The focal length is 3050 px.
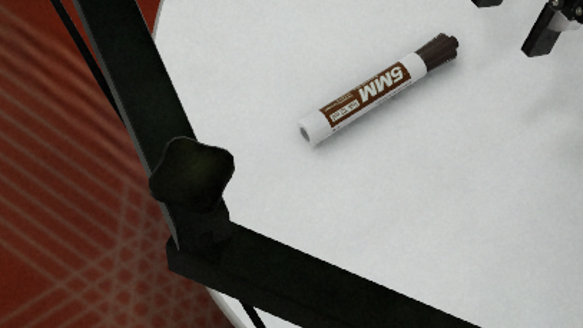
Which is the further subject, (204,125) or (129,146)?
(129,146)

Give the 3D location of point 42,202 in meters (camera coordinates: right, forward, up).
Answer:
(-0.184, 2.250, -0.029)

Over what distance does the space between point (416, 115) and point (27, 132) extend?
1.391 feet

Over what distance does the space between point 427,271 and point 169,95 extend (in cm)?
69.0

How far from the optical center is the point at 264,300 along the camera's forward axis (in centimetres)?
121.6

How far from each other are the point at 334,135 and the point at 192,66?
0.353 feet

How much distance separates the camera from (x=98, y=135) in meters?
2.280

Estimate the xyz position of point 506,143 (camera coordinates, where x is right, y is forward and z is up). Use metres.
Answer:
(0.138, 1.948, 0.013)

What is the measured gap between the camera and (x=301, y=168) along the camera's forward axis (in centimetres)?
194.3

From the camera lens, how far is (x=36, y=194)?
2254mm

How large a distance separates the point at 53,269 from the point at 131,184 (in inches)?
3.57

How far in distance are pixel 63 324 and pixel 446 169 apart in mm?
383

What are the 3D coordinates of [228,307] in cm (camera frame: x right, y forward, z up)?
(-3.9, 189.0, -8.9)

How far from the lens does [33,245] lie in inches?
87.81

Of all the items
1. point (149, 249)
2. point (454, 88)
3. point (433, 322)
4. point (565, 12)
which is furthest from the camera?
point (149, 249)

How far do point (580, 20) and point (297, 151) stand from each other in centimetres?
22.2

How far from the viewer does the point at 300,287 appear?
47.48 inches

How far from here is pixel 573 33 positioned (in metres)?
1.993

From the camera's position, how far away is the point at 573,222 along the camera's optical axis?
1.915 meters

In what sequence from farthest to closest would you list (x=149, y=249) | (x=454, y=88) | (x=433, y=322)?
(x=149, y=249), (x=454, y=88), (x=433, y=322)

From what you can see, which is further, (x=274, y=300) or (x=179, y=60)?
(x=179, y=60)

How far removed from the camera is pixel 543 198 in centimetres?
192.5

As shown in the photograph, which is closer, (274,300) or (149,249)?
(274,300)
